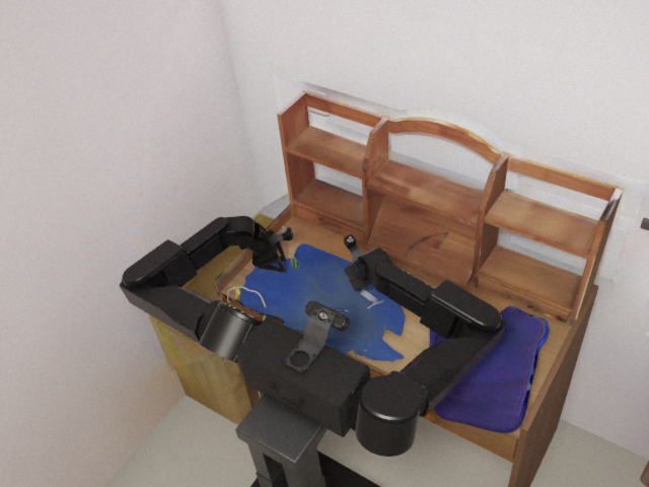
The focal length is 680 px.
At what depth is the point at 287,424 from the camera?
4.677 ft

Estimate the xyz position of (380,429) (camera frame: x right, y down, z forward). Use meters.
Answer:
(0.106, 0.352, 1.294)

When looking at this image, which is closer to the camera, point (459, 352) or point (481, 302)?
point (459, 352)

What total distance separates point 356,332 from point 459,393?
34.4cm

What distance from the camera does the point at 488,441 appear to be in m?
1.76

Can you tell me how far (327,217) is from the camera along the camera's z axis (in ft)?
7.14

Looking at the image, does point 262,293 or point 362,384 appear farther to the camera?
point 262,293

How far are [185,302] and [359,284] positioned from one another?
46.0 cm

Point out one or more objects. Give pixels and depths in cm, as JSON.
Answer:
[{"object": "wooden hutch drawer", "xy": [555, 310], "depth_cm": 186.4}]

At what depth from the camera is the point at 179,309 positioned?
159.4 cm

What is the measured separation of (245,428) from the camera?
142.7cm

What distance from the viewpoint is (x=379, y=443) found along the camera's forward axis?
1.31 metres

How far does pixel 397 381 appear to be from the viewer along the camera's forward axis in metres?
1.36

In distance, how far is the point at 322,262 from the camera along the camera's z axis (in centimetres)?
207.9

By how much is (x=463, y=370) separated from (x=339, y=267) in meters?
0.66

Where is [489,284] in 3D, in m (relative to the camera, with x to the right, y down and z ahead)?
(0.468, 0.117, 1.945)

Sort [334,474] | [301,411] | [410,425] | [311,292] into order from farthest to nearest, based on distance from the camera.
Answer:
[334,474]
[311,292]
[301,411]
[410,425]

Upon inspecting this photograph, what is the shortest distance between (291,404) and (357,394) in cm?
16.0
